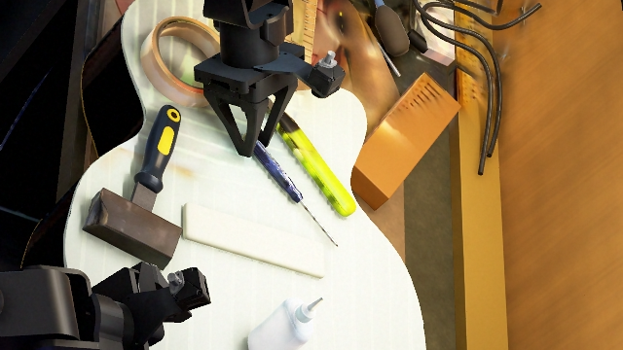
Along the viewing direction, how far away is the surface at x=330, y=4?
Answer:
about 2.27 m
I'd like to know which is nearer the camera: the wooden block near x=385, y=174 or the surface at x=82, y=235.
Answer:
the surface at x=82, y=235
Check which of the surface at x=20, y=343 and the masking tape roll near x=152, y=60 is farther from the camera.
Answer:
the masking tape roll near x=152, y=60
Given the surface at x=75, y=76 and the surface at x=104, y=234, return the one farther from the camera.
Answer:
the surface at x=75, y=76
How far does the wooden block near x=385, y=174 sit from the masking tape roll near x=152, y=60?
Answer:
about 0.35 m
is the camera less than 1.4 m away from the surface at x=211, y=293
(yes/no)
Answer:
no
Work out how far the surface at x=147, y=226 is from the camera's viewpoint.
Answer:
about 1.77 m
